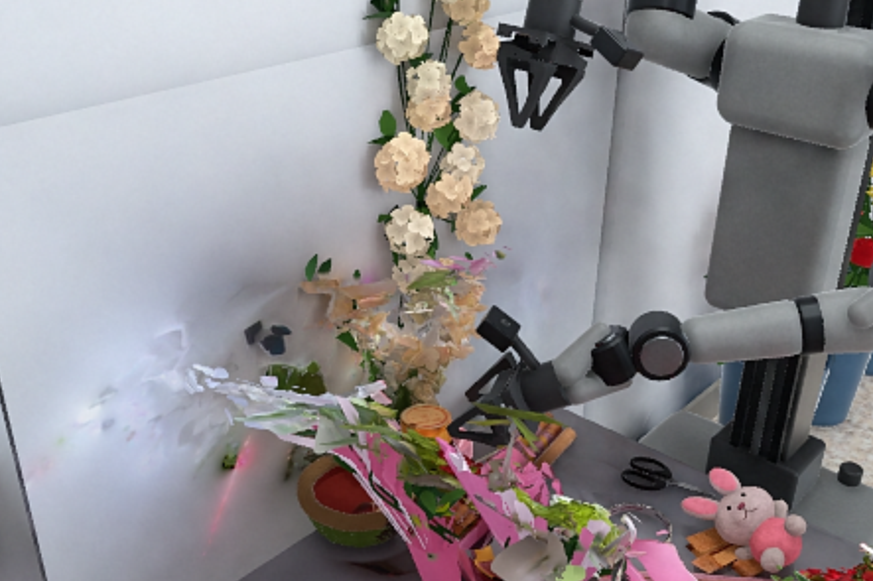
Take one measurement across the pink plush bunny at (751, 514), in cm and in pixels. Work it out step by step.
Actual size ≈ 7.1 cm
Opposite edges: (728, 541), (770, 494)
Size in the image = √((770 − 728)² + (541 − 494)²) = 63 px
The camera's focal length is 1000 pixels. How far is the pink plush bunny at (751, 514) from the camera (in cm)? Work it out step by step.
Distance = focal length × actual size / size in the image = 1000 × 7.1 / 63 = 112.7 cm
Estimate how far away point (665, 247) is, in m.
1.799
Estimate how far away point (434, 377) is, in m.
1.311
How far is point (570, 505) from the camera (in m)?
0.853
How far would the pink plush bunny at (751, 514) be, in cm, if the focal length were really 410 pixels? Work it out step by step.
Distance = focal length × actual size / size in the image = 410 × 7.1 / 63 = 46.2 cm
